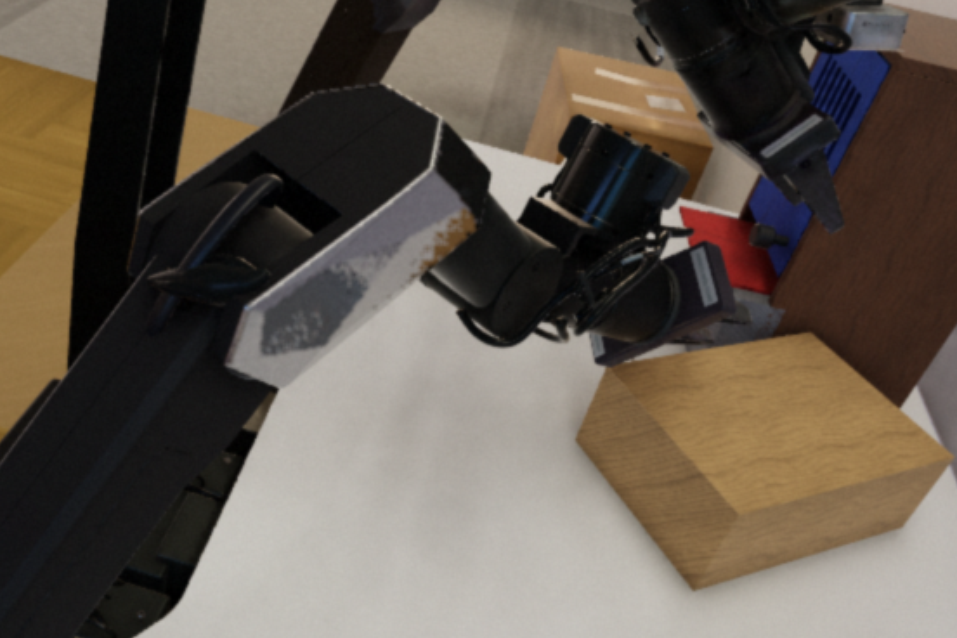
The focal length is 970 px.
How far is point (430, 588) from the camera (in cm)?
63.1
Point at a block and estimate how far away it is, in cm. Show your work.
Location: (739, 418)
Endpoints: (614, 490), (894, 405)
Size in pixels = sqrt((894 - 614)**2 + (490 - 405)**2) = 293 px
Real size ~ 23.5 cm
Depth = focal length * real size / size in pixels = 970 * 23.5 / 293 = 77.8 cm
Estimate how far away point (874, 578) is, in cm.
71.6
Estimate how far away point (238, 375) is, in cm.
38.1
